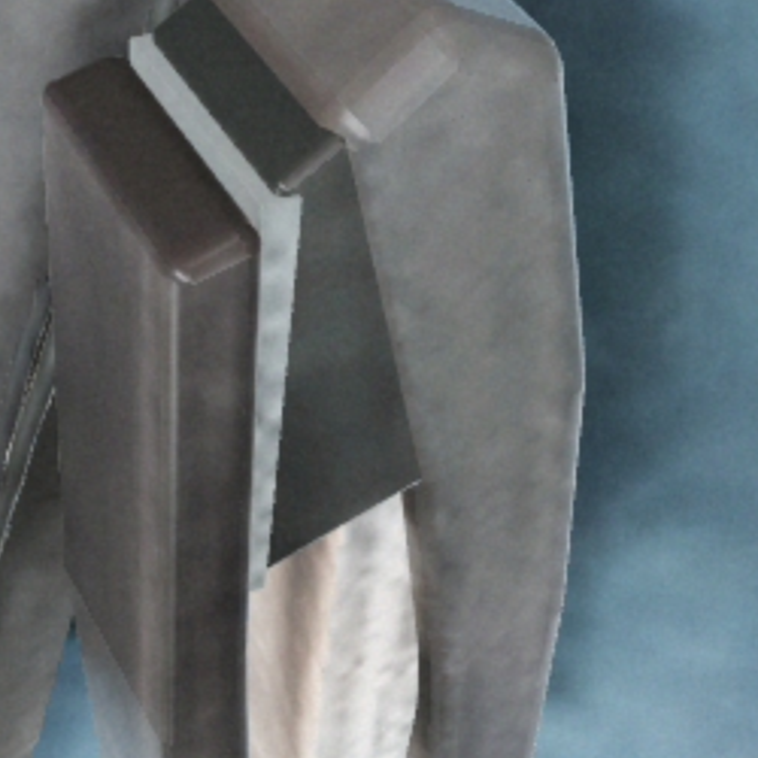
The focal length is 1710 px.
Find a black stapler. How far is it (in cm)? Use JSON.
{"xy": [289, 477], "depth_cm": 15.7}
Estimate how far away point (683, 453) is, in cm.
22.0
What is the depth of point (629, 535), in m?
0.228
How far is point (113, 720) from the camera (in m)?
0.197
